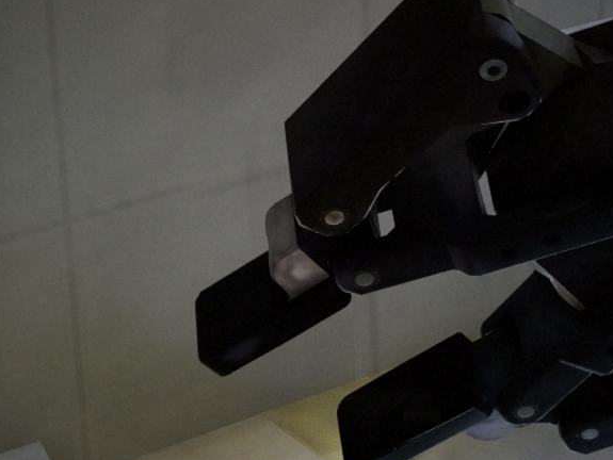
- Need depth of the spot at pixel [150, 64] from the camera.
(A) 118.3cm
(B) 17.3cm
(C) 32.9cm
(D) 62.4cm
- (D) 62.4cm
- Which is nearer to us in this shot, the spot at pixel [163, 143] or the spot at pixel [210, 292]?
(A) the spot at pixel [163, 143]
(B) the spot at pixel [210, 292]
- (B) the spot at pixel [210, 292]
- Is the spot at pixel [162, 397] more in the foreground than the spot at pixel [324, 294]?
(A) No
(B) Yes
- (A) No
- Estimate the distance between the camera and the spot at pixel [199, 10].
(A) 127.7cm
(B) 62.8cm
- (B) 62.8cm
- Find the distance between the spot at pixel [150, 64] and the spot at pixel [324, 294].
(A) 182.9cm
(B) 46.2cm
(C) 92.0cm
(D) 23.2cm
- (D) 23.2cm
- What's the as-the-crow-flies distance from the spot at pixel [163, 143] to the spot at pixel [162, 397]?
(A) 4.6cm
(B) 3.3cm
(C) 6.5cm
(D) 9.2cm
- (D) 9.2cm
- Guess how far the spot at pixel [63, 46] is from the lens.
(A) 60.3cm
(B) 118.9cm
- (A) 60.3cm
